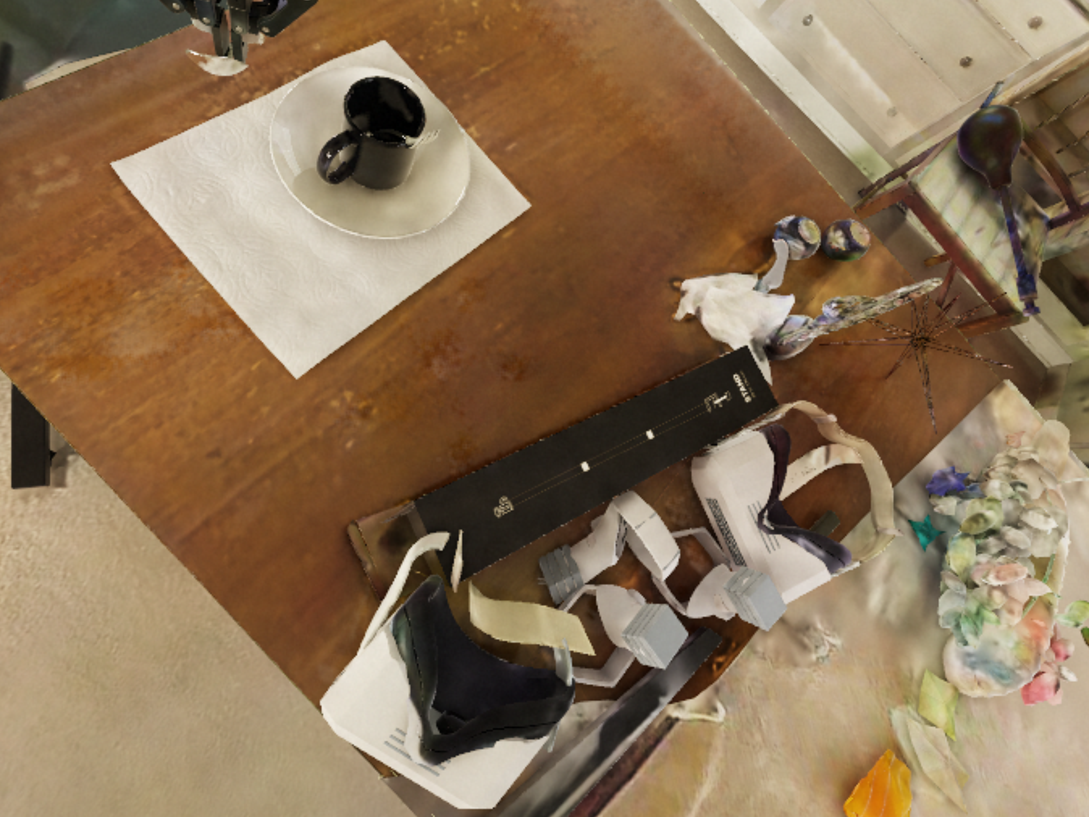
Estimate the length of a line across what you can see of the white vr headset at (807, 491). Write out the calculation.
Real size: about 22.3 cm
Edge pixels: (717, 539), (877, 455)
Size in pixels = sqrt((877 - 717)^2 + (539 - 455)^2) = 181 px
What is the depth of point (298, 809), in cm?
111.5
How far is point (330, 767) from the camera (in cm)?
115.2
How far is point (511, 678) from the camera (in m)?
0.533
